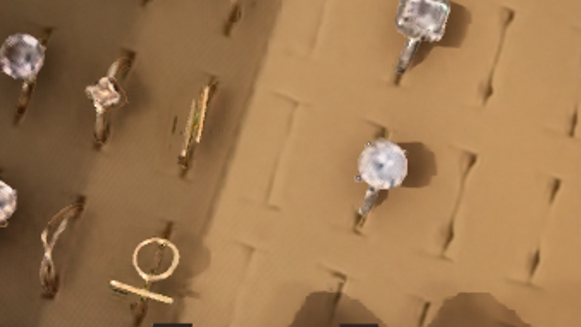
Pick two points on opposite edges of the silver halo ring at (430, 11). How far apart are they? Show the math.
True span: about 1.0 cm
Opposite edges: (395, 24), (441, 36)
Span in pixels = sqrt((441 - 395)^2 + (36 - 24)^2) = 48 px
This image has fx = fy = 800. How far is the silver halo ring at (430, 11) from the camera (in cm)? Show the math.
Distance from the camera = focal length * true span / span in pixels = 800 * 1.0 / 48 = 16.7 cm
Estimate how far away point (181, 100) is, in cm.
17.9
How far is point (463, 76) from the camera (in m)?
0.180
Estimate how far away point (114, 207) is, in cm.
17.7
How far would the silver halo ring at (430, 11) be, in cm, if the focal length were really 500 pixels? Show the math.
Distance from the camera = focal length * true span / span in pixels = 500 * 1.0 / 48 = 10.4 cm
